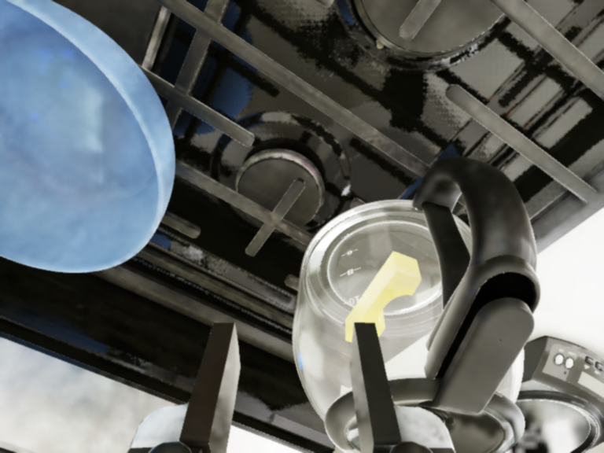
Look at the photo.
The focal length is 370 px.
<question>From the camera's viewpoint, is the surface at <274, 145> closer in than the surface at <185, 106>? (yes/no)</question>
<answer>No</answer>
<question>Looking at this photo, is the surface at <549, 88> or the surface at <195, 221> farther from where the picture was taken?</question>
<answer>The surface at <195, 221></answer>
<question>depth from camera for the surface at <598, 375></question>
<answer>About 391 millimeters</answer>
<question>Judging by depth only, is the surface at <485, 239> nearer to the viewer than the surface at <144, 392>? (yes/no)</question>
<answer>Yes</answer>
